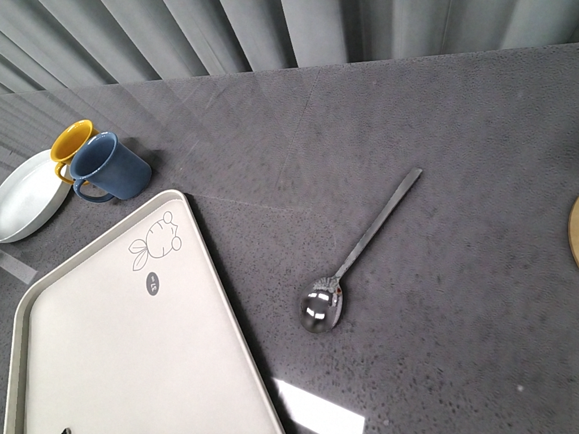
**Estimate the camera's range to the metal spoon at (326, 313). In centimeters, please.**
20.8

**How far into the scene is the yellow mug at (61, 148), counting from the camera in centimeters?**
38.3

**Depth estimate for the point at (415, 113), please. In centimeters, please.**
27.8

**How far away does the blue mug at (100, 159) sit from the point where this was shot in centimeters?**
36.8

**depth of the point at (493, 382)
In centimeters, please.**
16.9

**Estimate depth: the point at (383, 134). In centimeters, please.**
28.0

